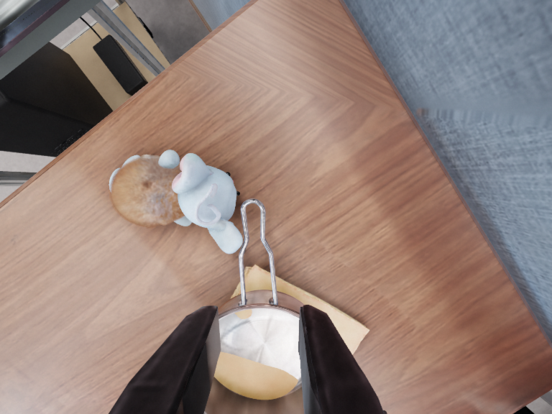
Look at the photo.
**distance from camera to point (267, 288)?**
Approximately 15.2 centimetres.

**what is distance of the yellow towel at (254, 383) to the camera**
Approximately 15.6 centimetres.

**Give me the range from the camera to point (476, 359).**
Approximately 16.8 centimetres.

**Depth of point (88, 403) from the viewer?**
Approximately 16.7 centimetres.

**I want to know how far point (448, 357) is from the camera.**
Approximately 16.7 centimetres.

